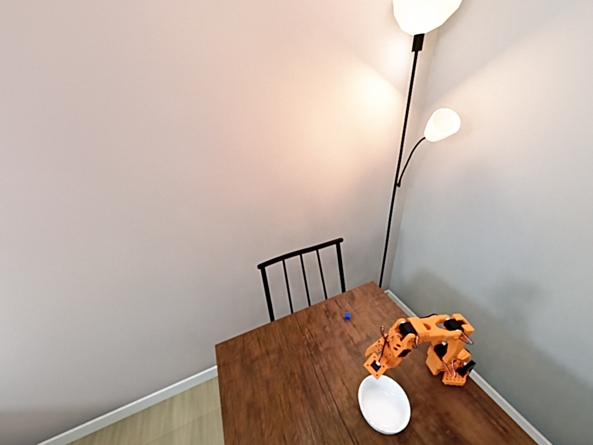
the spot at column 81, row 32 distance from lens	610 millimetres
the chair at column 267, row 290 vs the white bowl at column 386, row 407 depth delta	392 millimetres
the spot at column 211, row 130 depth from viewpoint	837 millimetres
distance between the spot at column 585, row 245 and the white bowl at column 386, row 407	868 millimetres
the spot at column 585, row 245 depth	762 millimetres
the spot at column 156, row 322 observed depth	1116 millimetres
